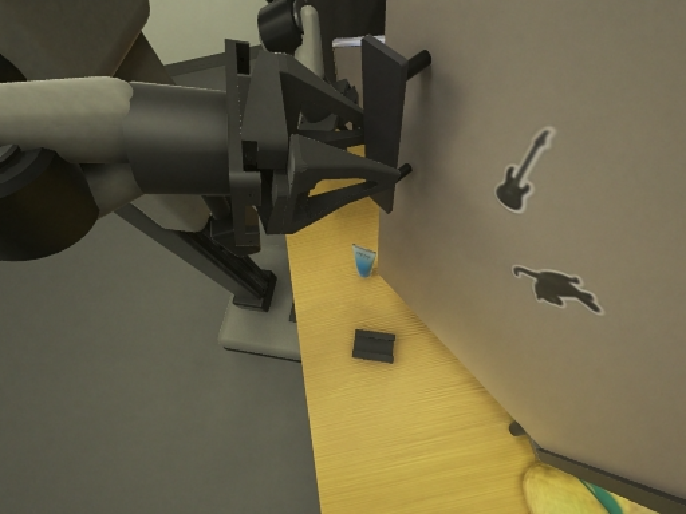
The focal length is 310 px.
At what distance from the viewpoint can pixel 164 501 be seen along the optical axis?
1.220 meters

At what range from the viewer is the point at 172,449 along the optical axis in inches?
50.73

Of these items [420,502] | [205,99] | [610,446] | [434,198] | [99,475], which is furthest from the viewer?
[99,475]

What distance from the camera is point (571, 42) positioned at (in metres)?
0.116

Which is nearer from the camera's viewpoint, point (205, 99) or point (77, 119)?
point (77, 119)

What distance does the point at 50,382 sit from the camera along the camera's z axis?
56.80 inches

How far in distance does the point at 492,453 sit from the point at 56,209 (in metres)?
0.700

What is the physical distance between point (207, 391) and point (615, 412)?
57.37 inches

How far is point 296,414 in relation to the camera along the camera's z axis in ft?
4.256

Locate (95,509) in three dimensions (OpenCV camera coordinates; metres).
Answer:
(-0.975, 0.996, 1.230)

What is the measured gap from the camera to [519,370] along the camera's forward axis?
342 millimetres

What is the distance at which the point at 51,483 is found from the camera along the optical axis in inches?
50.34

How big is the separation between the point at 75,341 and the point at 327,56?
5.850 feet

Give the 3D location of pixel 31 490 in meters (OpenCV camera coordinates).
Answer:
(-1.274, 0.956, 1.276)

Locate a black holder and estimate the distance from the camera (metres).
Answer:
[373, 347], 0.653 metres

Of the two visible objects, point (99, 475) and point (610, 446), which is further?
point (99, 475)

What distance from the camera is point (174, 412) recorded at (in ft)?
4.403

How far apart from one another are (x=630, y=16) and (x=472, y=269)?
20.7 centimetres
